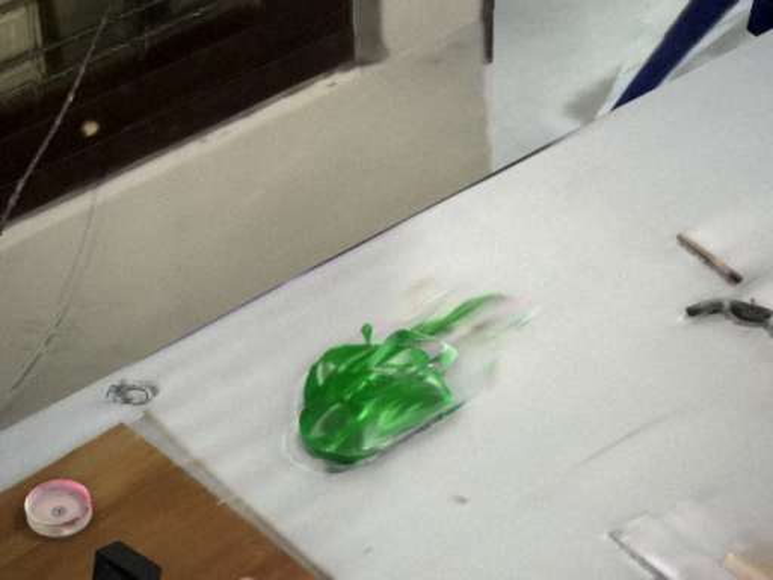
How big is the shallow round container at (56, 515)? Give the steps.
Actual size ≈ 5.4 cm
Opposite edges: (26, 514), (90, 503)
Size in the image = √((90 - 26)² + (514 - 503)²) = 65 px
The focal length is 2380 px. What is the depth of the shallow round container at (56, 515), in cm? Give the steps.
Distance = focal length × actual size / size in the image = 2380 × 5.4 / 65 = 197.7 cm
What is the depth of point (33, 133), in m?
2.609
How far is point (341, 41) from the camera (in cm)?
286.0
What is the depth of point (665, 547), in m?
1.868
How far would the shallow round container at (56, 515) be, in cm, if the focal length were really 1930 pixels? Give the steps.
Distance = focal length × actual size / size in the image = 1930 × 5.4 / 65 = 160.3 cm
